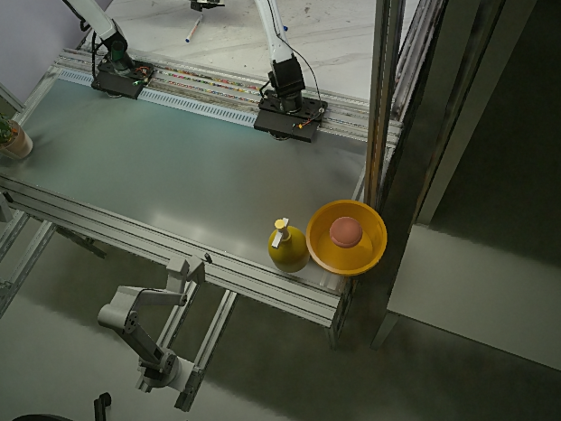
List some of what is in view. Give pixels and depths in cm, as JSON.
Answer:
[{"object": "yellow spray bottle", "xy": [285, 256], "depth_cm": 92.0}, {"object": "potted plant", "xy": [1, 136], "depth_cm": 120.5}]

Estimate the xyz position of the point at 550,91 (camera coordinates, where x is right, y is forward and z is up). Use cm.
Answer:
(73.6, 112.7, 32.2)

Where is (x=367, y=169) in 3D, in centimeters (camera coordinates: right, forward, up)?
(18.9, 88.8, 8.8)

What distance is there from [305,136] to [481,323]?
65.1 centimetres

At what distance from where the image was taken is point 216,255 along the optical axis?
1067 mm

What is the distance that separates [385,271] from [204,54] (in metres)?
1.117

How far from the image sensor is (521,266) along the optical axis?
0.937 m

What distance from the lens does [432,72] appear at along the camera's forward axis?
216.1 cm

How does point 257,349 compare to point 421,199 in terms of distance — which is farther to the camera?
point 257,349

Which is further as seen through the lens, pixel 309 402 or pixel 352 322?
pixel 352 322

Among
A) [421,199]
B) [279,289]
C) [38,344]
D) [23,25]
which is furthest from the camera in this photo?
[38,344]

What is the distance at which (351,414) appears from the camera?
4.988 feet

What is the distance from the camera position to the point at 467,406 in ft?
4.850

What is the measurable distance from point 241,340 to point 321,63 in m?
1.130

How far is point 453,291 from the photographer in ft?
3.066

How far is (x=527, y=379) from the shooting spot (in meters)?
1.490

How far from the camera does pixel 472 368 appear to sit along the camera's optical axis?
153.2cm

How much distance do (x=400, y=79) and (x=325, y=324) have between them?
2.535ft
